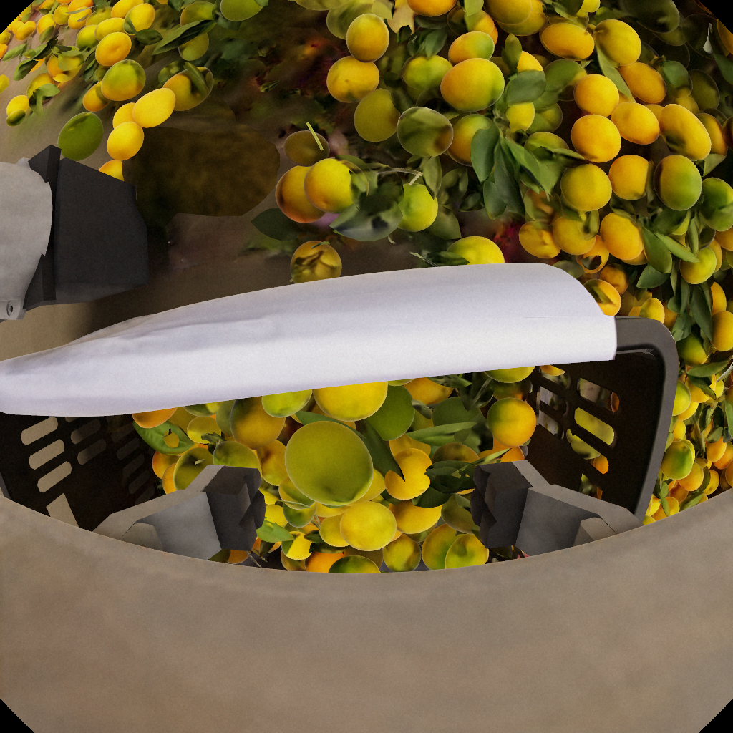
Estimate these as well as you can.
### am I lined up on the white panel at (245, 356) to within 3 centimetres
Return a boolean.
false

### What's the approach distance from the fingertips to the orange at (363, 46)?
18.5 centimetres

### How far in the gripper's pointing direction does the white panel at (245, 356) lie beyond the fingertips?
4.4 centimetres

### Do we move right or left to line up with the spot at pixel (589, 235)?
right

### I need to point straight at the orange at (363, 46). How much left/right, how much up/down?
left by 0.3 centimetres, then up by 29.8 centimetres

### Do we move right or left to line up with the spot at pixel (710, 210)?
right

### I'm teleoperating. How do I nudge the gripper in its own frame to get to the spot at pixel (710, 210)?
right by 35.6 centimetres, then up by 17.3 centimetres, then forward by 14.2 centimetres

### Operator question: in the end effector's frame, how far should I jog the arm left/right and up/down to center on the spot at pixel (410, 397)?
right by 4.0 centimetres, then down by 3.8 centimetres

